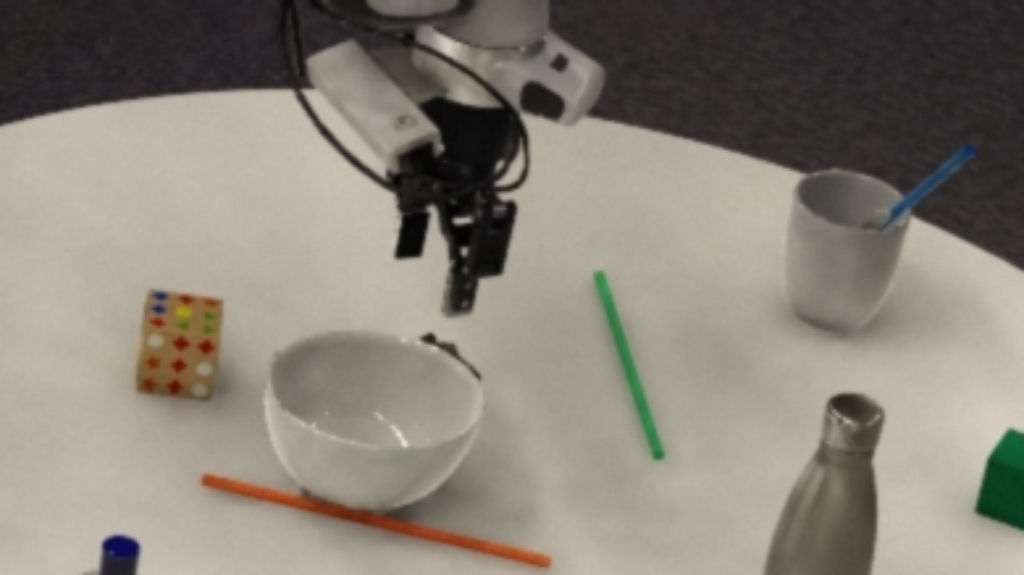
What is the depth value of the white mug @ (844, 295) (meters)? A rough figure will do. 4.0 meters
